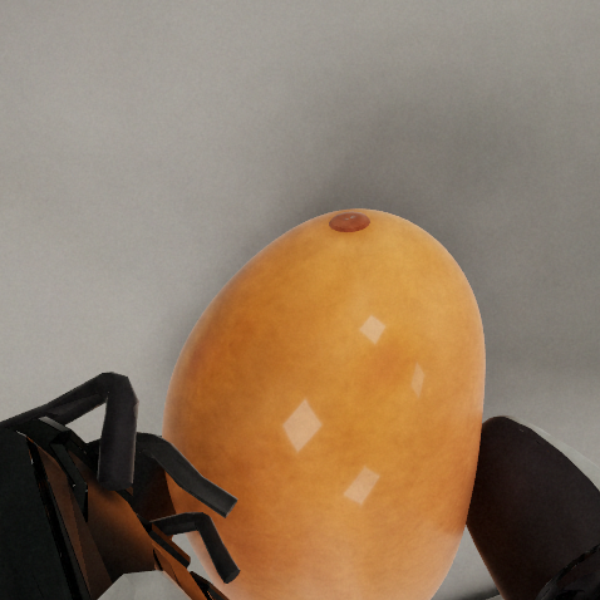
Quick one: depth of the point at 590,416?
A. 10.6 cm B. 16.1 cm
B

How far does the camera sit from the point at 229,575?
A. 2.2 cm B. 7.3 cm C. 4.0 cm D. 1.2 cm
B

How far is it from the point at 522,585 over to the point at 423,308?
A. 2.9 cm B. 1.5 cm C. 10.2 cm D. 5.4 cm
D

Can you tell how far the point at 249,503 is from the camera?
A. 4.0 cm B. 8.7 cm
B

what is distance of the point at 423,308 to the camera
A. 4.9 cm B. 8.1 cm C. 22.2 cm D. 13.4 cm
B

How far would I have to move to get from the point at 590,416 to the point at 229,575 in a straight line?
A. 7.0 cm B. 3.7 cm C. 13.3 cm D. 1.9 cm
C

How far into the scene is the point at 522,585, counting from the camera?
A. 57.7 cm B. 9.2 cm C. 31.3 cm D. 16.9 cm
B

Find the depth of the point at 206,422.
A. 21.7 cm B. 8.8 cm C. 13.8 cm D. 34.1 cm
B

